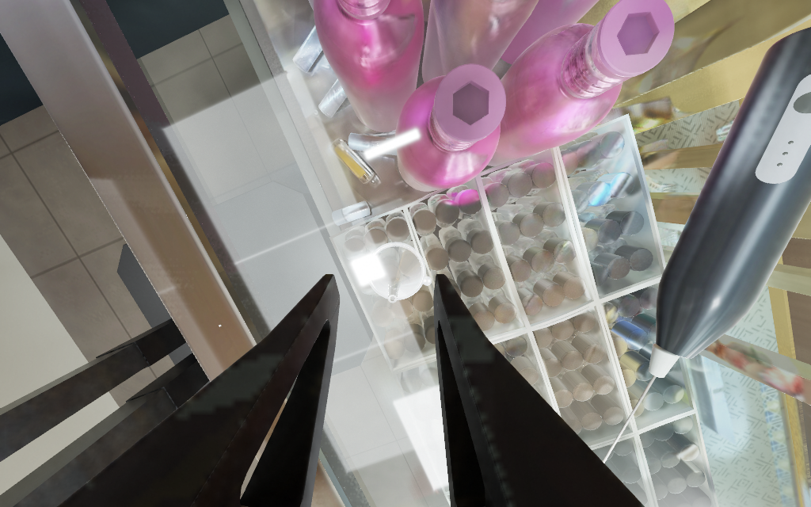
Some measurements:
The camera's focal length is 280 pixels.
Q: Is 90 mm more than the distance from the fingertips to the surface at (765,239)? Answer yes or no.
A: No.
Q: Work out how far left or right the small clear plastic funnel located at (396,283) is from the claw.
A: 3 mm to the right.
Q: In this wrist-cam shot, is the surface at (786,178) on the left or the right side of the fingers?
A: Right.
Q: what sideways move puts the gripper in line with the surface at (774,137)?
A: 146 mm to the right.
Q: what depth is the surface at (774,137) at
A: 105 mm.
